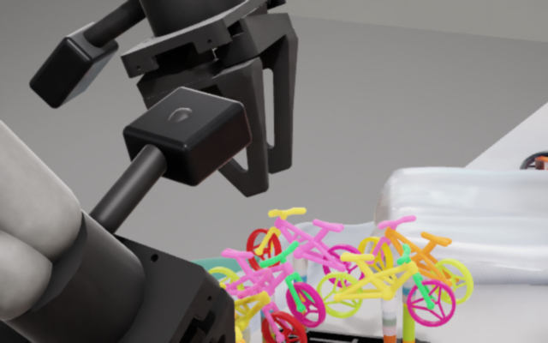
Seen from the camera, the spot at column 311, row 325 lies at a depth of 36 in.
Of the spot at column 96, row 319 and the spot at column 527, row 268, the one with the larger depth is the spot at column 527, row 268.
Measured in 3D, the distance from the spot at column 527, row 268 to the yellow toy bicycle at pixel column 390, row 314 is 7 in.
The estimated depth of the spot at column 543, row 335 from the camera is 39 in.
